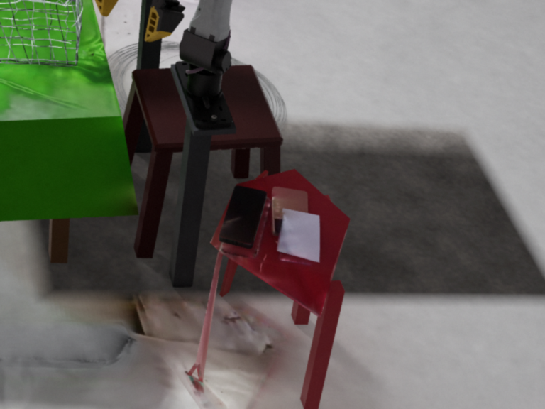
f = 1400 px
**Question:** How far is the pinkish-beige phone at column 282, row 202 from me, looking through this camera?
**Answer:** About 264 cm from the camera.

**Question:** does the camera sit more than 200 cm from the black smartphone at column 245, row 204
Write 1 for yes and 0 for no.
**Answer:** 1

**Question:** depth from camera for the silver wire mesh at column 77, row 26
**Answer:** Estimated at 270 cm.

